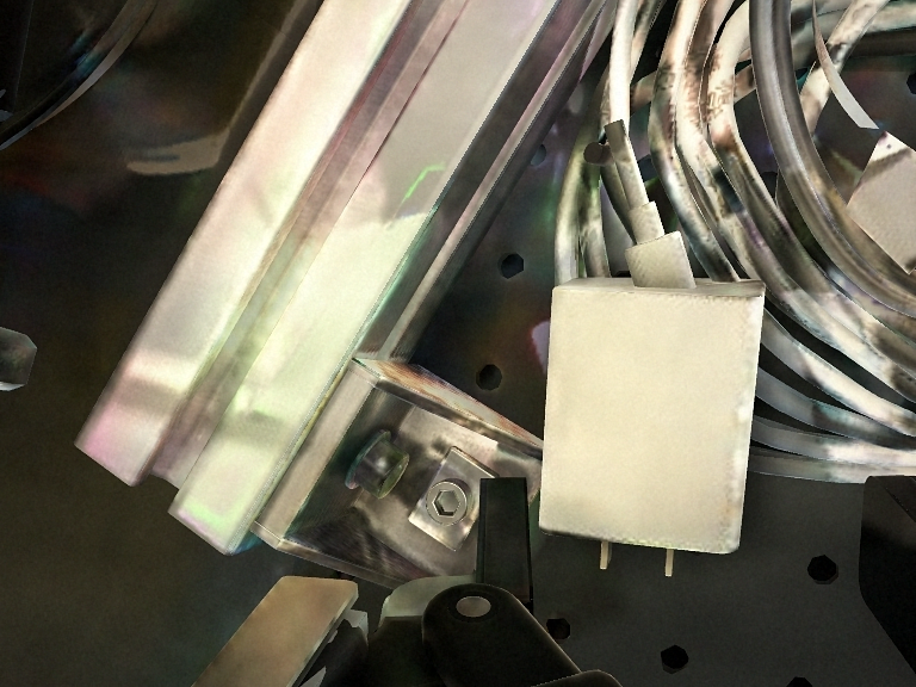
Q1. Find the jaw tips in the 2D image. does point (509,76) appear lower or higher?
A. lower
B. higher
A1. B.

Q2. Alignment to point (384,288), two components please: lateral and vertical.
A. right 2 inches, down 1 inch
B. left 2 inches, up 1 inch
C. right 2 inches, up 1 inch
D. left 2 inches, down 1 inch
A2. B.

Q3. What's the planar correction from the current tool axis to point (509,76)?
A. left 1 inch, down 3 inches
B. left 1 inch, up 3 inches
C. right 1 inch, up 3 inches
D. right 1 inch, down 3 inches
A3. B.

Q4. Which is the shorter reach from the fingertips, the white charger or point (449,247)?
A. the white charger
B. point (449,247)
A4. A.

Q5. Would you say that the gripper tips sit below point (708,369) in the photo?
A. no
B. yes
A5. B.

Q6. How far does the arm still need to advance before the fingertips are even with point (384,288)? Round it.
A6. 1 inch

